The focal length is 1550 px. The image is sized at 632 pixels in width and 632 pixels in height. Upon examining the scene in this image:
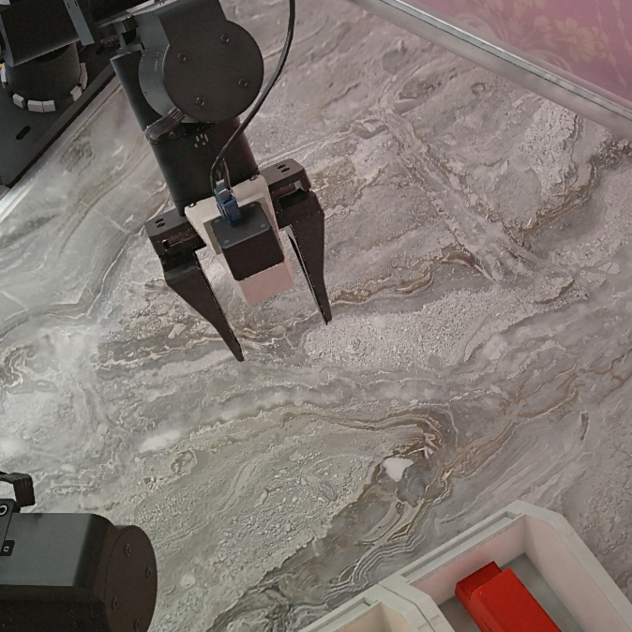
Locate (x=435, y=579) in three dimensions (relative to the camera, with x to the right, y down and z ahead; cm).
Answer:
(8.2, 18.1, 106.8)

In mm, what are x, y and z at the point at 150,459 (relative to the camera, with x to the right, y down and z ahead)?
(-123, 107, 1153)

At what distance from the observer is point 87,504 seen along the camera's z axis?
1.13 meters

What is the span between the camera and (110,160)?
4.249 feet

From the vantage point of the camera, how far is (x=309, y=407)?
117.8 cm

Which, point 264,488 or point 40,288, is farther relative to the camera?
point 40,288

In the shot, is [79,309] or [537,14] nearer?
[79,309]

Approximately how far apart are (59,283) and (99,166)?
118 mm

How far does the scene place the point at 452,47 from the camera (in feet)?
4.67

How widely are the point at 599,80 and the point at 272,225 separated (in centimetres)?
60.5

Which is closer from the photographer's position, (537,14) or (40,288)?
(40,288)

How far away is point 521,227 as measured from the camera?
1.27m

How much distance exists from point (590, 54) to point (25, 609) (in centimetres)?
84.7

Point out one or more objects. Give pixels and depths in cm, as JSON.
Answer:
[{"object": "red toy brick", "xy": [490, 601], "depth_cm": 104.4}]

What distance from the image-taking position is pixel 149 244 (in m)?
1.25

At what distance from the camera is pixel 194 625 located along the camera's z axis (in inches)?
42.81

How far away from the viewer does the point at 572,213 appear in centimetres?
127.4

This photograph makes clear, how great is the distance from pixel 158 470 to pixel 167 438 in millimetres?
27
